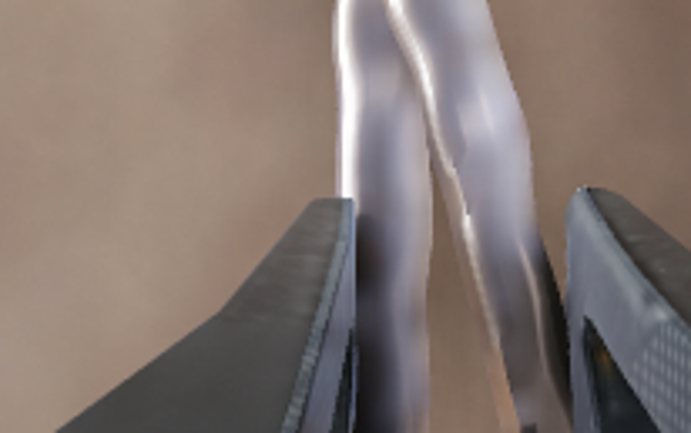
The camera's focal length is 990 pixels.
[request] Compare the depth of point (x=652, y=350) and point (x=410, y=28). Which is farther? Format: JSON
[reply] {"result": "point (x=410, y=28)"}
[request] Identify whichever of point (x=612, y=401) and point (x=535, y=62) lies farther from the camera. Format: JSON
[reply] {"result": "point (x=535, y=62)"}
[request] For point (x=172, y=394) and point (x=605, y=219), which is farther from the camera? Format: JSON
[reply] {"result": "point (x=605, y=219)"}
[request] Give the 3D distance separating point (x=410, y=28) and point (x=652, y=350). (in inches) Round it. Format: JSON
[reply] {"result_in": 2}
[request] Calculate the distance from point (x=605, y=219) to point (x=145, y=68). (in inches) Round it. Format: JSON
[reply] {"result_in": 3}
[request] Please report the distance between the lens and point (x=145, y=68). (in inches) Round it. Format: JSON
[reply] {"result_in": 6}
